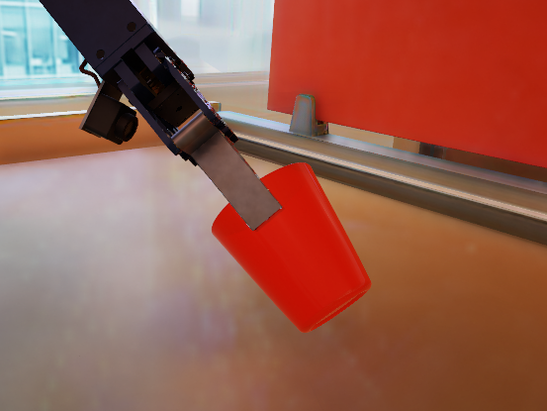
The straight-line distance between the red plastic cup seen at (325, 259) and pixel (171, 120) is 0.13 m.
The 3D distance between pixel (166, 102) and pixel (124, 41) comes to 0.04 m.
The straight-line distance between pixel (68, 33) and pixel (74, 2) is 0.02 m.
